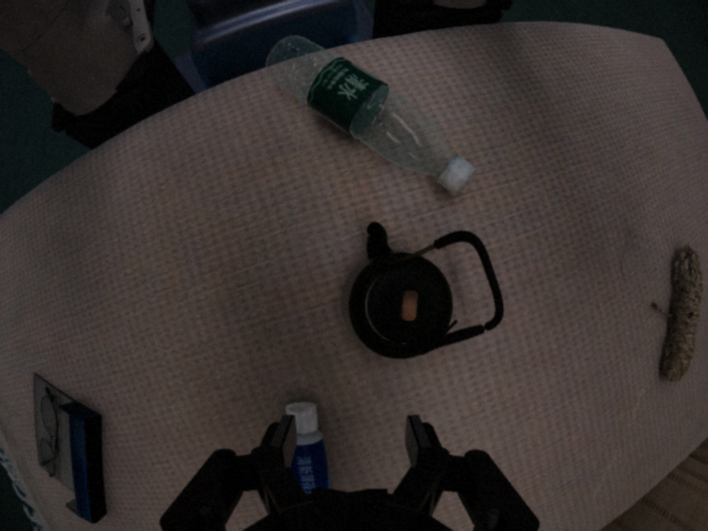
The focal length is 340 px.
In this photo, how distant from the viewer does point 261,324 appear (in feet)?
1.022

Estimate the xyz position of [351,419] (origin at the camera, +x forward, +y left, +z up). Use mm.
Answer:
(306, 3, -150)

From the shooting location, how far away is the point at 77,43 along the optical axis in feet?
0.746

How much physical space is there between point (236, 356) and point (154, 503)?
243 millimetres

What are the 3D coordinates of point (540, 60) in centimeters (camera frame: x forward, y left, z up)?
(34.2, -24.7, 27.2)

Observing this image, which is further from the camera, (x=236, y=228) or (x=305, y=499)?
(x=236, y=228)

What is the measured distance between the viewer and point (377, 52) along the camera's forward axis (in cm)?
33.6

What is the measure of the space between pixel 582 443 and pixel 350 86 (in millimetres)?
469

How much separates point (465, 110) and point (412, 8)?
0.533ft

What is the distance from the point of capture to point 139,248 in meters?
0.315

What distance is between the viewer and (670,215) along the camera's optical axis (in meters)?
0.330

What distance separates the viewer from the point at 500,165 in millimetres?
328

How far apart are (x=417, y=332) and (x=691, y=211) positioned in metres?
0.503

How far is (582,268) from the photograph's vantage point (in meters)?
0.321

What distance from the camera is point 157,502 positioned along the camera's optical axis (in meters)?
0.291

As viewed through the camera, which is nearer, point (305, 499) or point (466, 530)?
point (305, 499)

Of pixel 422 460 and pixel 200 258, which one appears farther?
pixel 200 258
